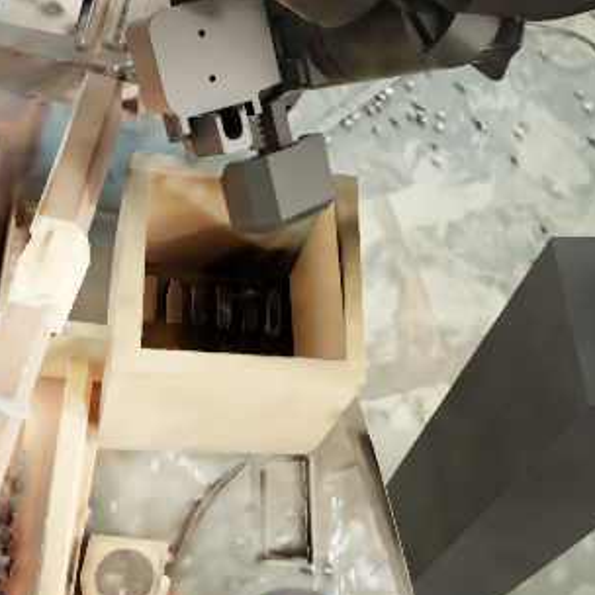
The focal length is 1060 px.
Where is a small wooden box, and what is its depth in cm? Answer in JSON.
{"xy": [155, 408], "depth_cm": 63.1}
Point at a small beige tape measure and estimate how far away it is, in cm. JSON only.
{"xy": [130, 592], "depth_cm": 62.7}
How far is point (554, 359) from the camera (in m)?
0.820
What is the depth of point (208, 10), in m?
0.465
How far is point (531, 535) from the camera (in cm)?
107.2
